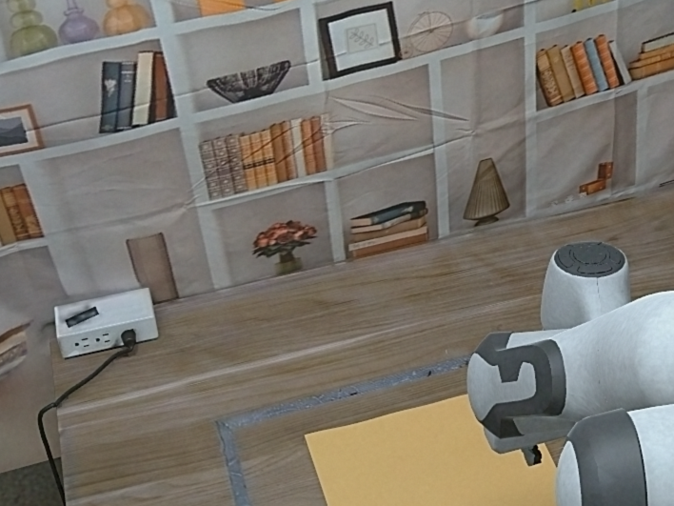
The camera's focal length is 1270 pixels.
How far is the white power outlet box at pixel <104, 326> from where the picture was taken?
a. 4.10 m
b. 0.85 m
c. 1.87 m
c. 1.87 m
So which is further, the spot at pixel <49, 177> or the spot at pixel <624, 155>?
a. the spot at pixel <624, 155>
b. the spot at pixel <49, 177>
a. the spot at pixel <624, 155>
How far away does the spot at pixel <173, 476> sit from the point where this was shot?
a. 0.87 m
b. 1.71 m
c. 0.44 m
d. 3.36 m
b. 1.71 m
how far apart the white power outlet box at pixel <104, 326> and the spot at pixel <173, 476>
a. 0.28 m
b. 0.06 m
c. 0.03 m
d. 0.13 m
a. 0.28 m
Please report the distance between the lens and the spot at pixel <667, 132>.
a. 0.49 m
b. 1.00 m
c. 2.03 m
c. 2.03 m
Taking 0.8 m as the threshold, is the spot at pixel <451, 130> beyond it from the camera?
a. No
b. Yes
b. Yes
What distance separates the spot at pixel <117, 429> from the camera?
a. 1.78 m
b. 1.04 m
a. 1.78 m
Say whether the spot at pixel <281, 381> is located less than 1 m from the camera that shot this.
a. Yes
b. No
b. No
